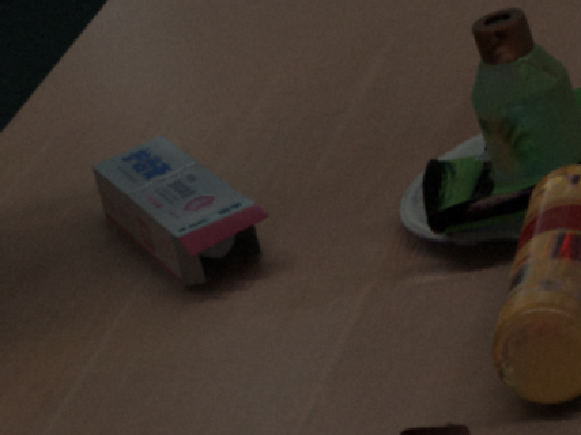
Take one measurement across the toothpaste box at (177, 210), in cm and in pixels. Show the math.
True size ≈ 7.5 cm
Edge pixels: (142, 250), (212, 171)
Size in pixels = √((212 - 142)² + (250 - 171)²) = 106 px
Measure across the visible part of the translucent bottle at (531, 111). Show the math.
True size ≈ 6.4 cm
Edge pixels: (480, 128), (575, 97)
Size in pixels = √((575 - 480)² + (128 - 97)²) = 100 px
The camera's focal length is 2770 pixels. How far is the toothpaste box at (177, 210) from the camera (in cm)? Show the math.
Distance = focal length × true size / size in pixels = 2770 × 7.5 / 106 = 196.0 cm
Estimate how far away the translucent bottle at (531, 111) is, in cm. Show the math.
Distance = focal length × true size / size in pixels = 2770 × 6.4 / 100 = 177.3 cm
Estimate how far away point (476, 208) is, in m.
1.70
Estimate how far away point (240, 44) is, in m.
2.28
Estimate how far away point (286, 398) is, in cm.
163.6
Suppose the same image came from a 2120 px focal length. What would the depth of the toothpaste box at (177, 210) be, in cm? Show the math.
Distance = focal length × true size / size in pixels = 2120 × 7.5 / 106 = 150.0 cm
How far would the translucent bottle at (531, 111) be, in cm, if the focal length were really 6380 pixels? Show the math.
Distance = focal length × true size / size in pixels = 6380 × 6.4 / 100 = 408.3 cm
